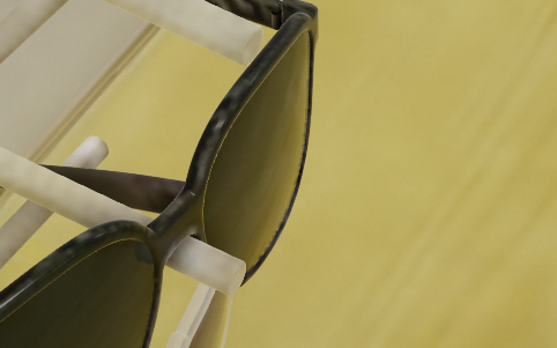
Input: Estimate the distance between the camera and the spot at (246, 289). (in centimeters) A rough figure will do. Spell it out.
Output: Fifty-one centimetres.
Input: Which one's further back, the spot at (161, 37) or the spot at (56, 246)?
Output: The spot at (161, 37).
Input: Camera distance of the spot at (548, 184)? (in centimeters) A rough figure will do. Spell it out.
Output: Fifty-five centimetres.
